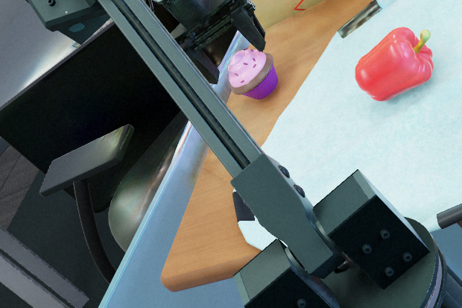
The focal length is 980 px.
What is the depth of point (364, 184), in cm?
50.4
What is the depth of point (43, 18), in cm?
64.4
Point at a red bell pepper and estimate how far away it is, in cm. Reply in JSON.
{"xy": [378, 72], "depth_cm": 78.8}
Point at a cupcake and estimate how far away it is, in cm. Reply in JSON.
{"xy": [246, 65], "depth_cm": 96.4}
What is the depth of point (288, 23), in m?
1.067
